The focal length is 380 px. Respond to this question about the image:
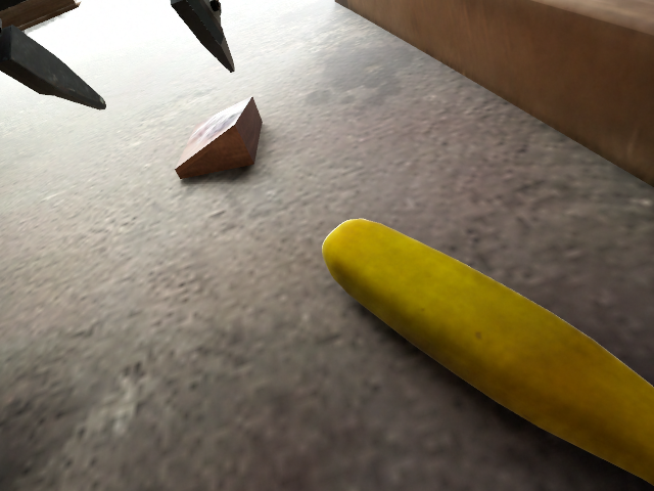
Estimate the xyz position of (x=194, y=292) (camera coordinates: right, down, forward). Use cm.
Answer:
(-7.3, 2.6, 21.1)

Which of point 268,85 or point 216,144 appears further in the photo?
point 268,85

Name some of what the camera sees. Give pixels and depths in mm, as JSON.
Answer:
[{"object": "small reddish brown block", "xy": [208, 151], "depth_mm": 280}, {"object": "yellow handled chisel", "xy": [570, 386], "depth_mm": 104}]

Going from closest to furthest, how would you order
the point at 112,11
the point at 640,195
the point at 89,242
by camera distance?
the point at 640,195 < the point at 89,242 < the point at 112,11

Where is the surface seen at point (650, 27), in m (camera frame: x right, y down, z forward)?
(0.127, -0.086, 0.150)

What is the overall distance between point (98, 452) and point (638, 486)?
195 mm

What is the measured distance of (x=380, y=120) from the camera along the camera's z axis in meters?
0.278

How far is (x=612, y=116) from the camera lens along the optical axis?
182 mm

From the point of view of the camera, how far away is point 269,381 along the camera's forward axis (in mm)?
164

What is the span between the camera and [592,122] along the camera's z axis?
7.68 inches

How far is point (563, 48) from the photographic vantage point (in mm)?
193

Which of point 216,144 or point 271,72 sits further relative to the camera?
point 271,72

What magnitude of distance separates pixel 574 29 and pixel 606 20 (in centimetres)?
1.8

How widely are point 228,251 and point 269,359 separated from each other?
80 mm

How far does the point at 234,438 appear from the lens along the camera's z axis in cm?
15.2

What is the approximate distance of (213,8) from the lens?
185mm

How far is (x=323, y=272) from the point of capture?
19.6 cm

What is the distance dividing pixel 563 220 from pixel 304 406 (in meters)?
0.144
